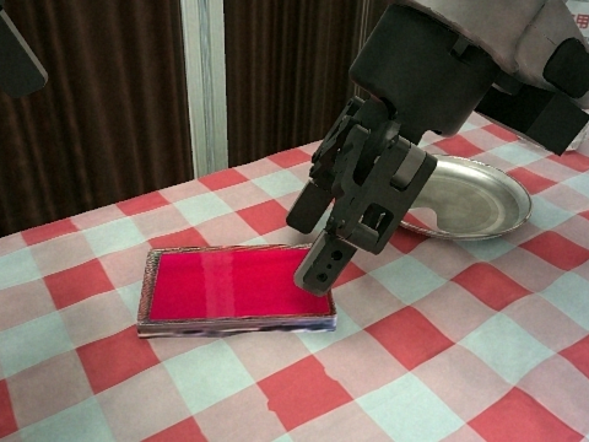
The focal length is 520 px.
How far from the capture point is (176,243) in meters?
0.40

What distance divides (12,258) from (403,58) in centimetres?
30.4

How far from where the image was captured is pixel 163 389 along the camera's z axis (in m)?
0.29

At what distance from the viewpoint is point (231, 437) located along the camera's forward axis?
0.27 metres

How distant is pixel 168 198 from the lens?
1.511ft

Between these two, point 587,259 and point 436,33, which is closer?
point 436,33

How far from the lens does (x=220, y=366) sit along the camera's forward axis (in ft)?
1.00

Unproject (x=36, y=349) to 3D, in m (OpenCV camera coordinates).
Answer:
(-0.156, 0.078, 0.308)

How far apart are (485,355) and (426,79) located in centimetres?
16.5

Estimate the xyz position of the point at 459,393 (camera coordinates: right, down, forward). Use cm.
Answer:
(9.2, 9.6, 30.0)

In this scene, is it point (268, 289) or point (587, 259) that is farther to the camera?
point (587, 259)

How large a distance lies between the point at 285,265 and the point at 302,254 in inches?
0.71

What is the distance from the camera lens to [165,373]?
0.961 feet

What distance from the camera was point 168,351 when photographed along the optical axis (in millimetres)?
310

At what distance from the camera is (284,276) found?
35.5 cm

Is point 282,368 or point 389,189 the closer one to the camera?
point 389,189

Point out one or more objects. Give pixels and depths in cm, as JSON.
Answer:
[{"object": "silver plate", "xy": [484, 206], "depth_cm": 46.5}]

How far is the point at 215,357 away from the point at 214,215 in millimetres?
155
